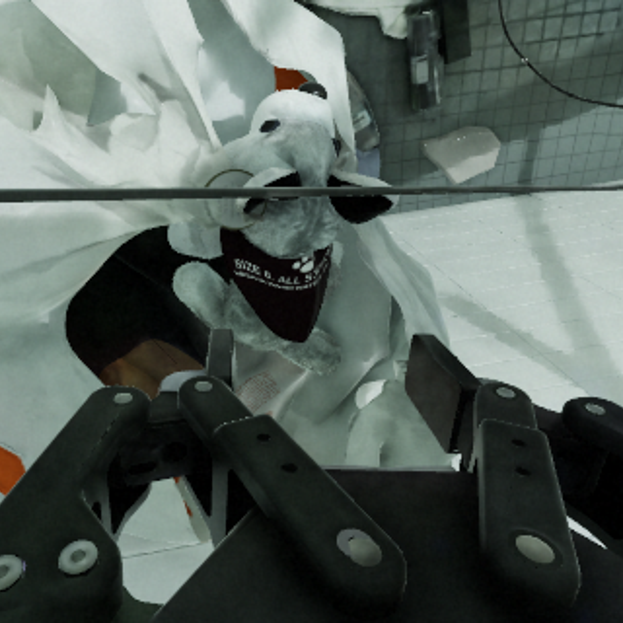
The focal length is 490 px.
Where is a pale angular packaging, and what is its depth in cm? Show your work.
Position in the image: (460, 156)
Edges: (436, 163), (500, 143)
Apparent size = sqrt((500 - 436)^2 + (163 - 143)^2) = 67 px
Actual size ≈ 18.3 cm
Distance = focal length * actual size / apparent size = 490 * 18.3 / 67 = 133.8 cm
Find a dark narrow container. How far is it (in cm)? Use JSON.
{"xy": [431, 92], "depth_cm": 121.9}
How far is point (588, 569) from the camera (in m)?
0.07
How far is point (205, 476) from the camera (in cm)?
12.0
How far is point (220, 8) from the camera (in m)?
0.25
